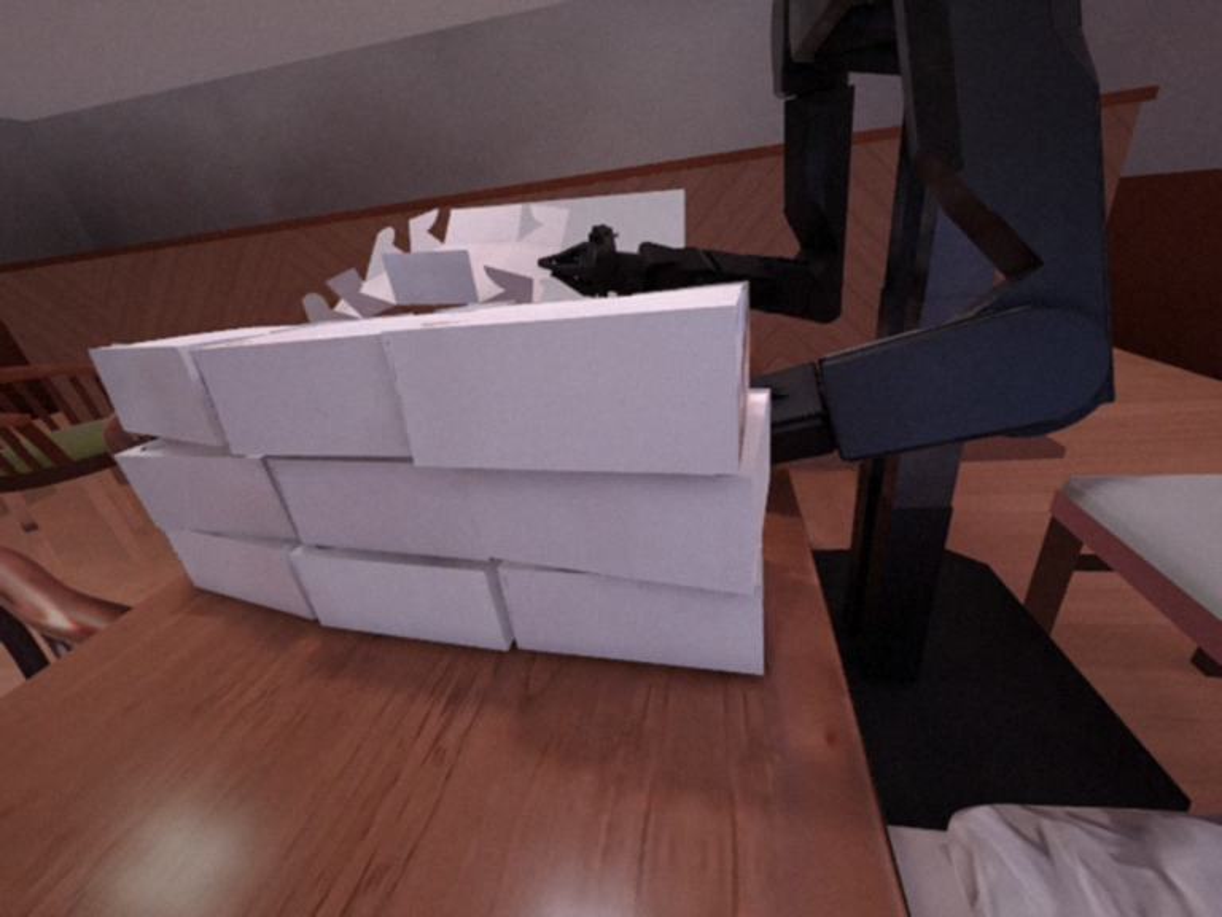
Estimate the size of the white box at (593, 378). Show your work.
True span ≈ 16.4 cm
Edges: (393, 378), (749, 378)
Apparent span = 749 − 393 = 356 px
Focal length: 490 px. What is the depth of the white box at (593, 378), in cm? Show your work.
Distance = focal length × true span ÷ apparent span = 490 × 16.4 ÷ 356 = 22.6 cm
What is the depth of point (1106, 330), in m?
0.316
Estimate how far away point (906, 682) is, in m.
0.830
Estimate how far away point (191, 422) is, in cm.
34.0
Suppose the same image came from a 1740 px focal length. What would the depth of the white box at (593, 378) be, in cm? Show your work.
Distance = focal length × true span ÷ apparent span = 1740 × 16.4 ÷ 356 = 80.2 cm
